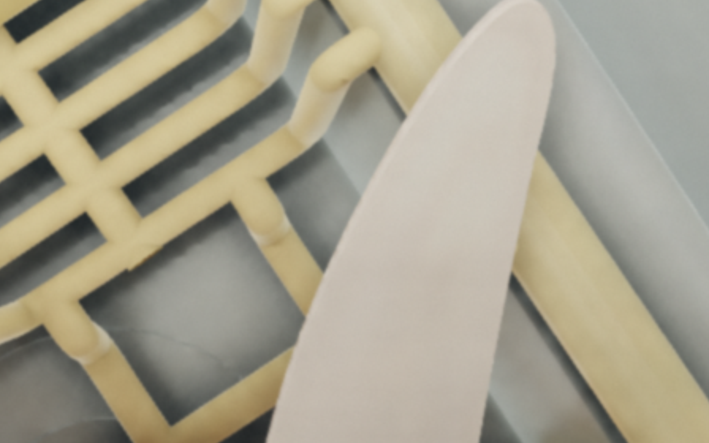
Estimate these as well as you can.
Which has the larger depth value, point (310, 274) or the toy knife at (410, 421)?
point (310, 274)

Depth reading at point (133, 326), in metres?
0.234 m

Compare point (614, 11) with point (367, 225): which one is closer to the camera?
point (367, 225)

